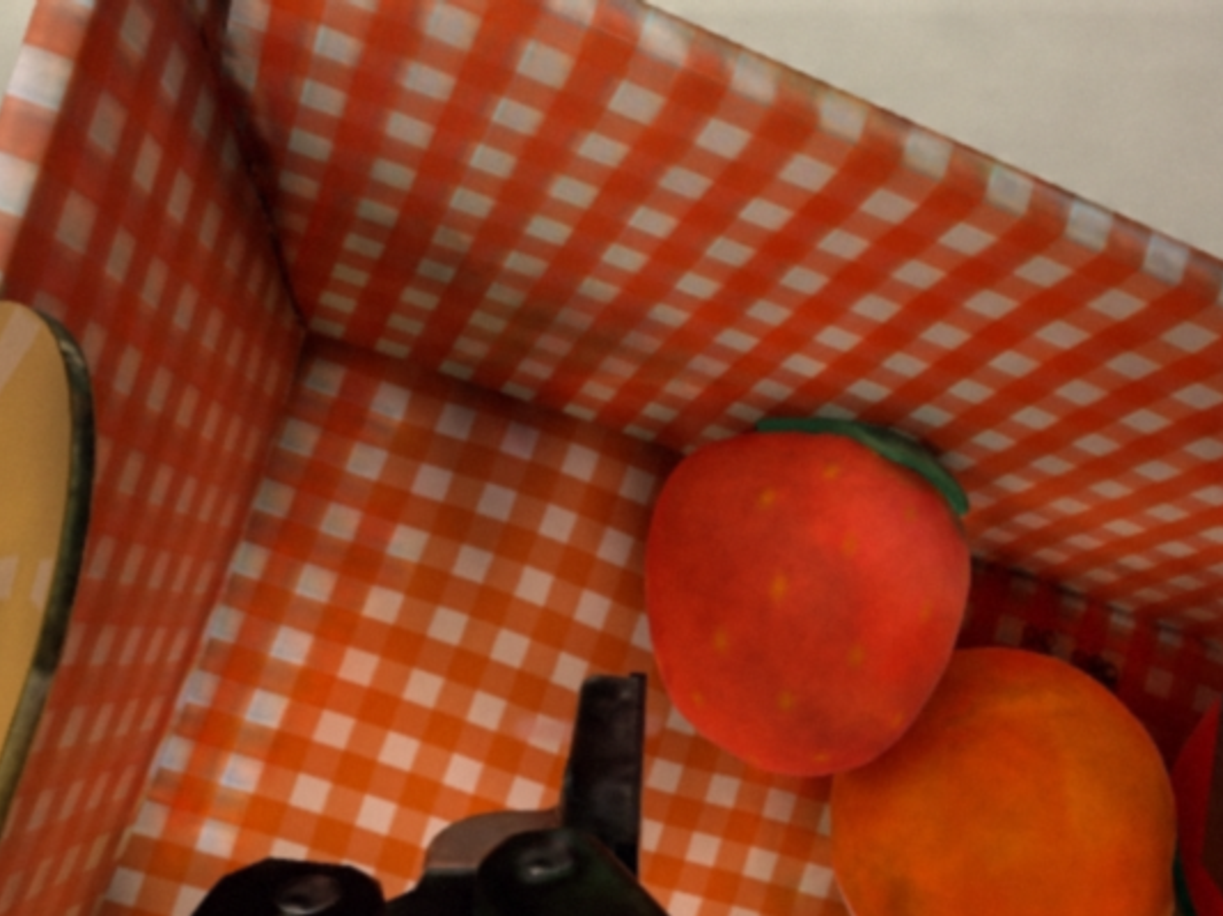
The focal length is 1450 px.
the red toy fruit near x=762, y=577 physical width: 4.6 cm
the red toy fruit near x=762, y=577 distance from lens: 19.9 cm
